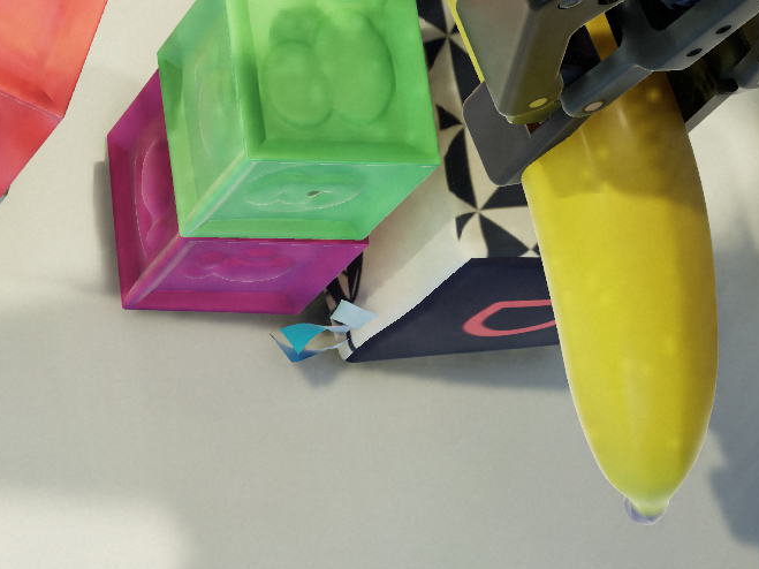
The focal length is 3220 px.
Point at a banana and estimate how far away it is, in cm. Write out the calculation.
Location: (657, 232)
Edge pixels: (555, 320), (716, 283)
Apparent size = √((716 − 555)² + (320 − 283)²) = 165 px
True size ≈ 3.7 cm
Distance = focal length × true size / apparent size = 3220 × 3.7 / 165 = 72.2 cm
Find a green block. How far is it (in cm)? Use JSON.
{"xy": [236, 78], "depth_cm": 80.8}
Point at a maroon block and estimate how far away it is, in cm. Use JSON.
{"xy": [210, 271], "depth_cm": 87.9}
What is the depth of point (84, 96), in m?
0.91
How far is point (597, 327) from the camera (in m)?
0.70
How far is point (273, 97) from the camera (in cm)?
81.4
